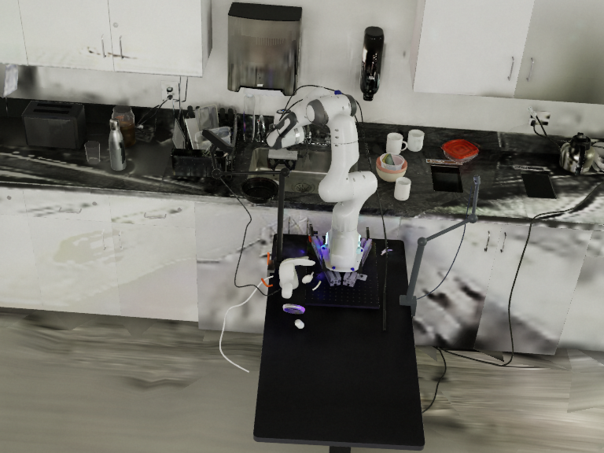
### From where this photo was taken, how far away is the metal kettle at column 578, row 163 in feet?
Its depth is about 13.6 ft.

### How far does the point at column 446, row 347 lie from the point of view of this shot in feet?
Looks like 14.5 ft.

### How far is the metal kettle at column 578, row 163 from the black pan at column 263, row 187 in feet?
Best guess: 5.0 ft.

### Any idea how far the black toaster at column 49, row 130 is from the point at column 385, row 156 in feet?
Estimated: 5.3 ft.

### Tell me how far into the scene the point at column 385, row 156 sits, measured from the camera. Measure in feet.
Close to 13.3 ft.

